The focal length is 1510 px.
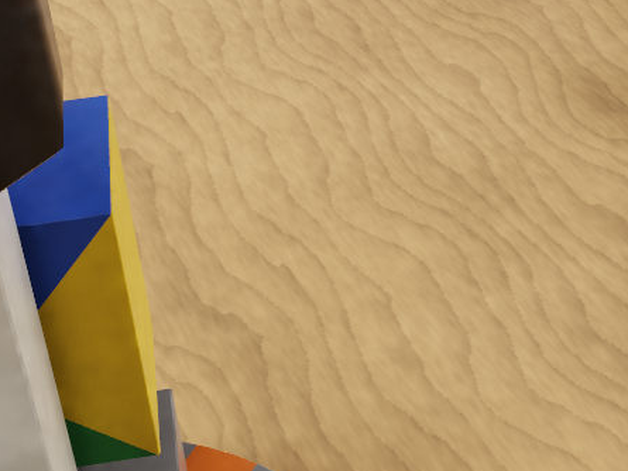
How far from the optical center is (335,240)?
0.300 m

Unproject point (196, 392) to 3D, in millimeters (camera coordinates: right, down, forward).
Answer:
(-21, 28, 269)

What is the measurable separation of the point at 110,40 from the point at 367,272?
115mm

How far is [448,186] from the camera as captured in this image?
1.023 ft

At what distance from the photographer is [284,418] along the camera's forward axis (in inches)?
10.30

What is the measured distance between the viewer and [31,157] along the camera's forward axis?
13.2 centimetres

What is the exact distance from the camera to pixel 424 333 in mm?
276

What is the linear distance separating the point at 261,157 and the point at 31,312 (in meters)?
0.170

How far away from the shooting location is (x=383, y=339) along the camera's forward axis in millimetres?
276

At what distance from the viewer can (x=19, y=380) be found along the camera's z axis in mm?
149

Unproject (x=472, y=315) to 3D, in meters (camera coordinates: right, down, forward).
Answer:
(0.029, 0.015, 0.279)

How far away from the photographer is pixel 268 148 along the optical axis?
328mm

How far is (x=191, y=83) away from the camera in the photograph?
0.353 m

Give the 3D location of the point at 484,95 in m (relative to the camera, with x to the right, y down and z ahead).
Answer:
(0.038, -0.032, 0.339)
